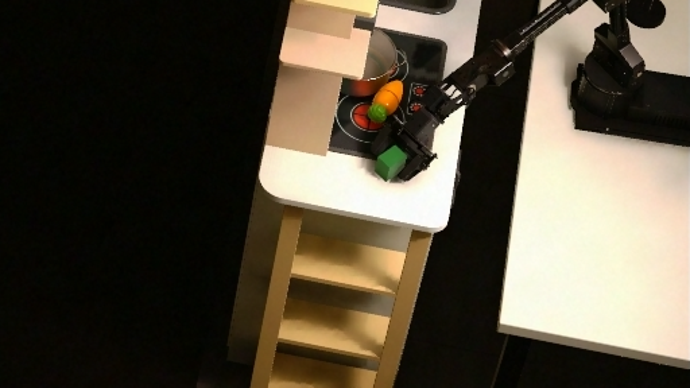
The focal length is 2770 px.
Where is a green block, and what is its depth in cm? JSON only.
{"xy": [386, 169], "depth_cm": 419.3}
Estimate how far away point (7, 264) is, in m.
4.705
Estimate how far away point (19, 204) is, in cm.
479.4
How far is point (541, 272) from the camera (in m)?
4.295
